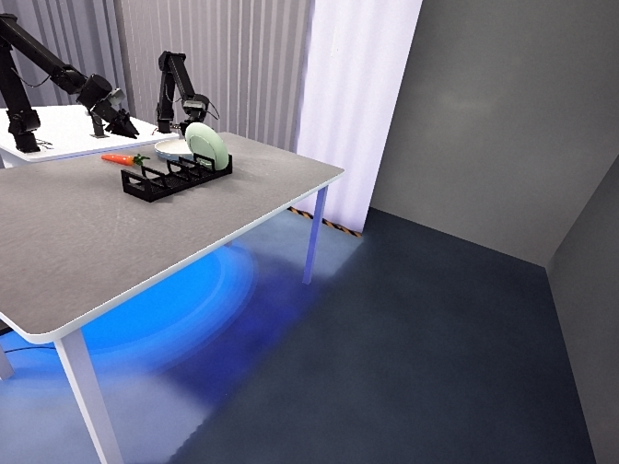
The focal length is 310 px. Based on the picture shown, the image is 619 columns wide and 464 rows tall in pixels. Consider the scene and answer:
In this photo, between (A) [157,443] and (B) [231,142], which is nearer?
(A) [157,443]

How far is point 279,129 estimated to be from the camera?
101.38 inches

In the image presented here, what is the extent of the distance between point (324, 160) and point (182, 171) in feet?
4.744

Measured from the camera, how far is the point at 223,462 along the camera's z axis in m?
1.072

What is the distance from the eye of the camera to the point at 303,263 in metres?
2.163

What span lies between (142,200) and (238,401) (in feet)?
2.828

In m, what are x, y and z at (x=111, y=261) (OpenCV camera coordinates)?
(-0.463, 0.069, 0.753)

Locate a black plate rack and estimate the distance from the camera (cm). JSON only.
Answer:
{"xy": [178, 179], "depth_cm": 119.0}

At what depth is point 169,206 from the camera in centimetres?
102.1

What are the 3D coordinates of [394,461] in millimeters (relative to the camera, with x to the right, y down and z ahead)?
(322, 861, 1137)

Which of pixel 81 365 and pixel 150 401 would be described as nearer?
pixel 81 365

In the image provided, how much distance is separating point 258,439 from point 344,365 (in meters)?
0.508

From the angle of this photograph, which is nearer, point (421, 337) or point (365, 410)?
point (365, 410)

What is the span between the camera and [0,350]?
118.0cm

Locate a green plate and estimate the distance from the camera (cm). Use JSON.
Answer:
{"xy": [213, 149], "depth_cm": 119.9}

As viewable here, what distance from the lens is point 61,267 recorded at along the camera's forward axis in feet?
2.332

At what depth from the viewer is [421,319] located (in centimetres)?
183.6

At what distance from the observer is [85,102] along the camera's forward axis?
110.1 cm

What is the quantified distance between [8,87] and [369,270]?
6.462 ft
